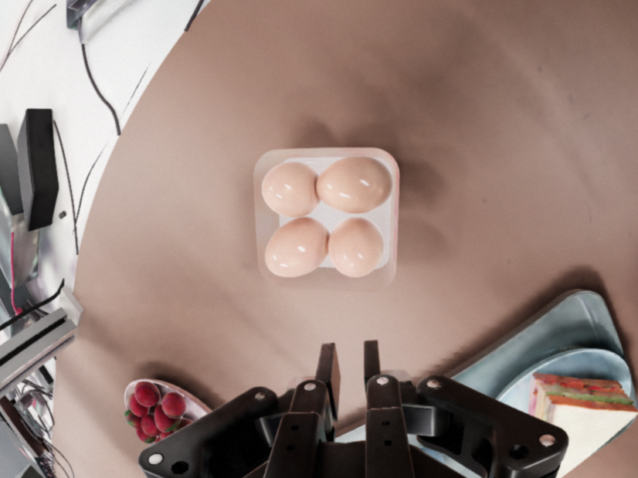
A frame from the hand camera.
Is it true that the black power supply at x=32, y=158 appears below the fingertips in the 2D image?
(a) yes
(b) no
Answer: b
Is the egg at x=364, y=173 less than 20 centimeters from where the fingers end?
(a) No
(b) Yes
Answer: b
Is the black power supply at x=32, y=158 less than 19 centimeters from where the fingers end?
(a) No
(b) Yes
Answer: a
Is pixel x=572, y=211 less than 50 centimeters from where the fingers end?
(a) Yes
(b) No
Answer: a
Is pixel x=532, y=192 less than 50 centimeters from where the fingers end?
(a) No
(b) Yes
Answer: b
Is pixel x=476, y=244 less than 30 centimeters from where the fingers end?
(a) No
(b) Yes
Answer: b
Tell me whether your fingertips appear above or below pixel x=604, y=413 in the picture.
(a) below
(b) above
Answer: b
